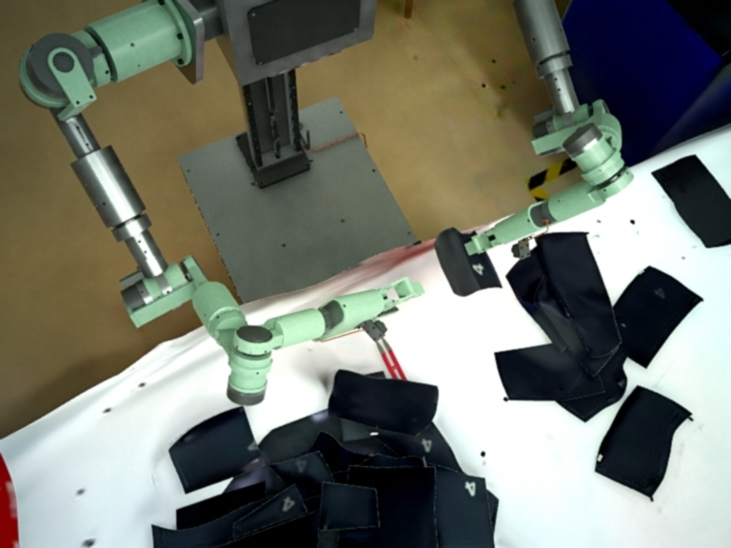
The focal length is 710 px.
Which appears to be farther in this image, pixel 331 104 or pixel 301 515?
pixel 331 104

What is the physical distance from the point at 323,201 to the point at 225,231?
297mm

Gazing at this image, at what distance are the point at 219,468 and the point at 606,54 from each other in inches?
68.99

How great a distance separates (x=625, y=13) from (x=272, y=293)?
134.6 centimetres

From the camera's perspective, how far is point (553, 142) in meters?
1.312

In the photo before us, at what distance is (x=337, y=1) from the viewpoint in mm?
1193

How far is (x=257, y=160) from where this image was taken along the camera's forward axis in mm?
2001

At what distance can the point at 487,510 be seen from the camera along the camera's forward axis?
1363mm

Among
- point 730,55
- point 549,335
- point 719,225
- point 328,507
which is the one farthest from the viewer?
point 730,55

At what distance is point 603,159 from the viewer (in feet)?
3.370

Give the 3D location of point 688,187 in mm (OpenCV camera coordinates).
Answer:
(792, -211, 1730)

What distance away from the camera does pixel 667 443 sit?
1495 millimetres

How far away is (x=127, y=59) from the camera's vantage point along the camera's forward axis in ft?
3.584

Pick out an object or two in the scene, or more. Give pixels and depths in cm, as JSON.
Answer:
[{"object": "black cloth", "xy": [375, 399], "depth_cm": 145.4}]

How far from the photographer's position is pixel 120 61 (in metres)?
1.087

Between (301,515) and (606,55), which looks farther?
(606,55)

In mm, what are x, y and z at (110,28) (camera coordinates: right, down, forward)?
(-389, -376, 1078)

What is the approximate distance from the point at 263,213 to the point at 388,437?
0.867 meters
